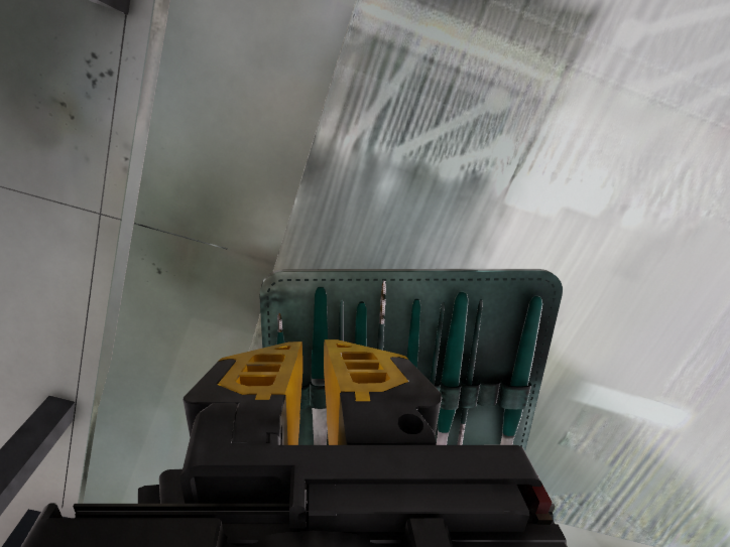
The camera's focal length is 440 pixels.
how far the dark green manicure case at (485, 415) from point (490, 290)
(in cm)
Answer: Around 6.7 cm.
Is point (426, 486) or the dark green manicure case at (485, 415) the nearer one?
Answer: Point (426, 486).
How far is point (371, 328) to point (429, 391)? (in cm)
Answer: Around 8.8 cm.
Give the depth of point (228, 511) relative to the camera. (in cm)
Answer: Around 8.1 cm.
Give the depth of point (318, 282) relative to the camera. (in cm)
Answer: Around 19.0 cm.
